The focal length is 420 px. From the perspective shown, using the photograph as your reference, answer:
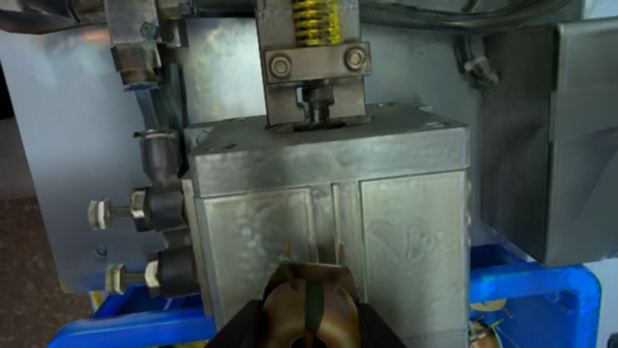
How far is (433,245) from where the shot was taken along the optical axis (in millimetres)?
144

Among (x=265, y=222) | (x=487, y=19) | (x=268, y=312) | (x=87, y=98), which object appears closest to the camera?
(x=268, y=312)

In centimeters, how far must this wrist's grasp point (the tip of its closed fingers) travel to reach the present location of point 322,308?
1.3

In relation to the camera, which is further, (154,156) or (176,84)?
(176,84)

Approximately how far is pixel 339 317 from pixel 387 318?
0.186 feet

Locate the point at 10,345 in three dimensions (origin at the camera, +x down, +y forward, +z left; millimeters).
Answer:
(441, 1084, 769)

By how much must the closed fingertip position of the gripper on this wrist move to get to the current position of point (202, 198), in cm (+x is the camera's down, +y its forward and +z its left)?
(-3.2, 2.1, 3.4)

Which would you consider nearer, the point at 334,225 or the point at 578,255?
the point at 334,225

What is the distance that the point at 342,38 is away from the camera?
165 mm

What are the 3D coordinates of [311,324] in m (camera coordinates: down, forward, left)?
(0.037, 0.103, -0.001)

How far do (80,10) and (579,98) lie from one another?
20.2cm

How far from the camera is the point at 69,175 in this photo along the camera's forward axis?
8.84 inches

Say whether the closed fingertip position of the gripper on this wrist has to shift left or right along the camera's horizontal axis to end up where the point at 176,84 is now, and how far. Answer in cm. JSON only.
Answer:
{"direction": "left", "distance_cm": 6.4}

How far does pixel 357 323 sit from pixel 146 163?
117 millimetres

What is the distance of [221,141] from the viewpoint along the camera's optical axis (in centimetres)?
15.3

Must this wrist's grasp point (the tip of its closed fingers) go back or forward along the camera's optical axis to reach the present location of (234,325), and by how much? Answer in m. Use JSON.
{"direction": "back", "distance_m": 0.022}

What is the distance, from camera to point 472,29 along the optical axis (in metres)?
0.196

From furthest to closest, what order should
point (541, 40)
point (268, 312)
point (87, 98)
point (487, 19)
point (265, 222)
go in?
point (87, 98) > point (487, 19) > point (541, 40) > point (265, 222) > point (268, 312)

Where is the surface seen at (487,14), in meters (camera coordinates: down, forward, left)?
(-0.074, 0.195, -0.082)

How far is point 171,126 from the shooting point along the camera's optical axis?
20.4 cm

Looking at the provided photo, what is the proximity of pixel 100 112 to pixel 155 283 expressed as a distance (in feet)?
0.317

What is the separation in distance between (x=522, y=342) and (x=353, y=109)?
8.38 inches

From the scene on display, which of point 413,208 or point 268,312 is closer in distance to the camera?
point 268,312

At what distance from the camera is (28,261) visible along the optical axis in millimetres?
1031

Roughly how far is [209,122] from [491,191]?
156 millimetres

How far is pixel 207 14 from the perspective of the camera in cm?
19.2

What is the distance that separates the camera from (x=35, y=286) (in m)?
1.048
